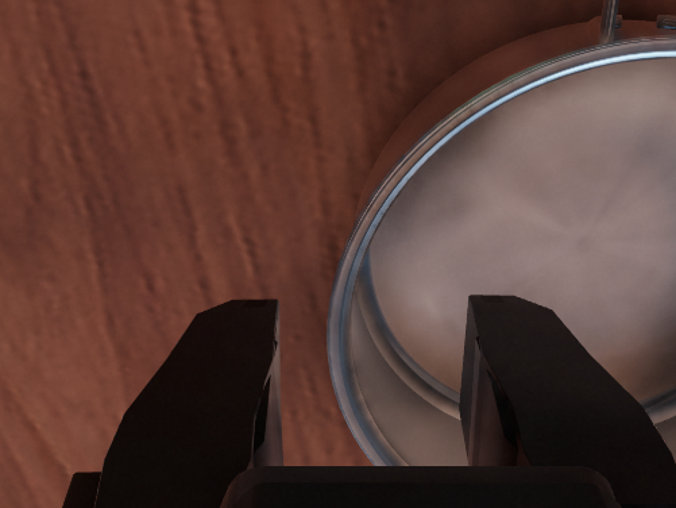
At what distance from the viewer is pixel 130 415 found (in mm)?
110

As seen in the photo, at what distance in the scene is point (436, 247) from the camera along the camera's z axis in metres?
0.177

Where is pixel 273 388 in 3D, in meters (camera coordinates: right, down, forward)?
(-0.008, 0.017, 0.125)

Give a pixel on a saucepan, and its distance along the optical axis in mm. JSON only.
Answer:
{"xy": [660, 237], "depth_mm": 178}

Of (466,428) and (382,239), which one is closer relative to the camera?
(466,428)

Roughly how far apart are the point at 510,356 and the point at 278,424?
3.3 cm

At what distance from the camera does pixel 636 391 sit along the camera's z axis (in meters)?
0.195

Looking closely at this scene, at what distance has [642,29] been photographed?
14.5cm

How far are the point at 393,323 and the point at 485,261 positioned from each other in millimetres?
22

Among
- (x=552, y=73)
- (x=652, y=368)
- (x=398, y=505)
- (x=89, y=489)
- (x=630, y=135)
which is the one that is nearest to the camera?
(x=398, y=505)

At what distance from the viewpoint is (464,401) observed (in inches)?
5.58

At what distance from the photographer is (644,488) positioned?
0.099 m

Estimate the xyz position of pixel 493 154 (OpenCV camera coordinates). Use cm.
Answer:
(2.8, -1.8, 16.8)

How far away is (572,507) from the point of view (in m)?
0.067

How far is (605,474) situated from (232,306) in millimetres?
58

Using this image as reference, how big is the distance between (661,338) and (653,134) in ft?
0.146

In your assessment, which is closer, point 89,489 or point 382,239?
point 89,489

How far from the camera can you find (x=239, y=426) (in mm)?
109
